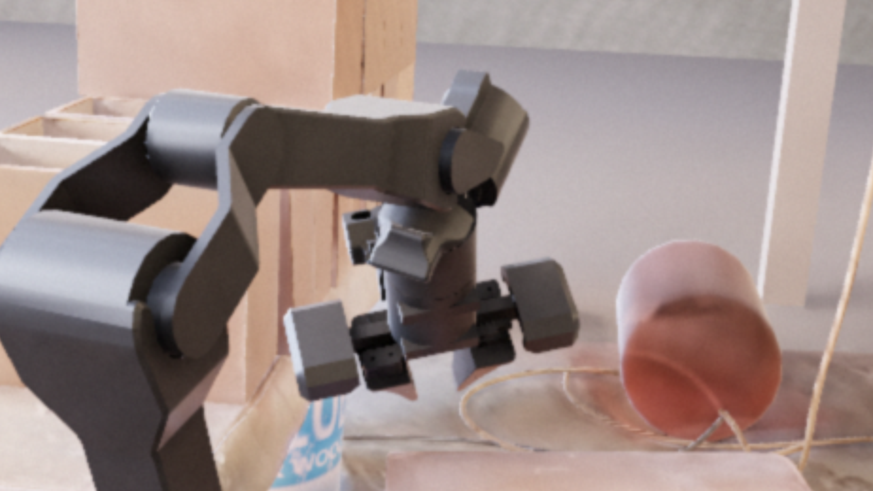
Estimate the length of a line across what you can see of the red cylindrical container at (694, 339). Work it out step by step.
Real size ≈ 25.7 cm
Edges: (619, 345), (774, 334)
Size in the image = √((774 - 619)² + (345 - 334)²) = 155 px
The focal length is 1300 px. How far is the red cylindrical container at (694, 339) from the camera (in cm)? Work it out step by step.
Distance from the camera = focal length · real size / size in the image = 1300 · 25.7 / 155 = 215.5 cm
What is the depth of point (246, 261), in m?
0.51
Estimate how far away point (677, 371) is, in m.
2.13
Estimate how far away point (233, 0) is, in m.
1.37
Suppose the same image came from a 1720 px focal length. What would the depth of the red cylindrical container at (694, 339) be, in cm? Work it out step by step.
Distance from the camera = focal length · real size / size in the image = 1720 · 25.7 / 155 = 285.2 cm
